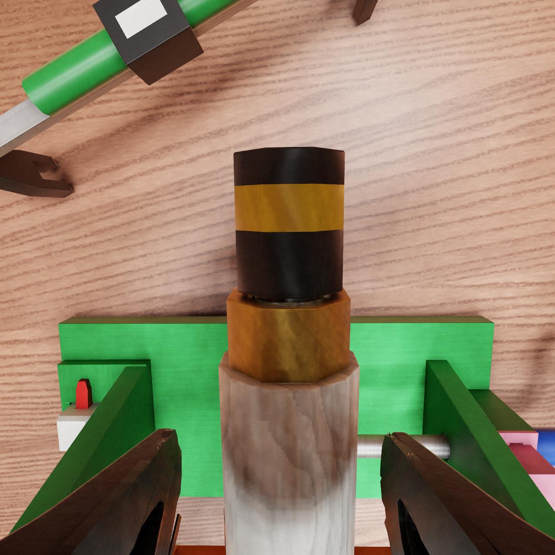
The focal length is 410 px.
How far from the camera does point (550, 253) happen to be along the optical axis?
9.70 inches

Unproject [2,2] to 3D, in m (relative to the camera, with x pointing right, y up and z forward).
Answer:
(-0.154, 0.154, 0.231)

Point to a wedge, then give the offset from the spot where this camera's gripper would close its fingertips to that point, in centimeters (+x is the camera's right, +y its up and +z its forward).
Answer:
(80, 393), offset (-11.2, -2.8, 14.5)

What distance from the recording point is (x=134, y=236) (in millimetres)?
251

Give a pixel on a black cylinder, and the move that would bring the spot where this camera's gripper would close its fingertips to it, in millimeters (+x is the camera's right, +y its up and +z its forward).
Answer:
(272, 219), offset (-2, 48, -18)

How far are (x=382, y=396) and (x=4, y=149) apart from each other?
0.737 feet

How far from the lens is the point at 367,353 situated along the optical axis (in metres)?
0.24

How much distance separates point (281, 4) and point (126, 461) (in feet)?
0.80

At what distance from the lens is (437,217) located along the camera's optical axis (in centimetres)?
24.4

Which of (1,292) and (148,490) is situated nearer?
(148,490)

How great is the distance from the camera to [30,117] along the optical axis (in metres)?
0.16

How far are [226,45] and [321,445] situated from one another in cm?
22.8

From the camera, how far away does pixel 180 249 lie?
251 millimetres

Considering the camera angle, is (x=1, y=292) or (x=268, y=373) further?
(x=1, y=292)

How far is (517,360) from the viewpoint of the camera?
0.845 ft

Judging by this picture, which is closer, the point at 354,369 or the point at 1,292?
the point at 354,369

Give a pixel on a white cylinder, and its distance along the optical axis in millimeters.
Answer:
(267, 402), 72 millimeters

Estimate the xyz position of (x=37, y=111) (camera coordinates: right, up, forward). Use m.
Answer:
(-0.093, 0.065, 0.161)

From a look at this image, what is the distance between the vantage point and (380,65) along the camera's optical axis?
0.759 feet

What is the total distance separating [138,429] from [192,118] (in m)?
0.18
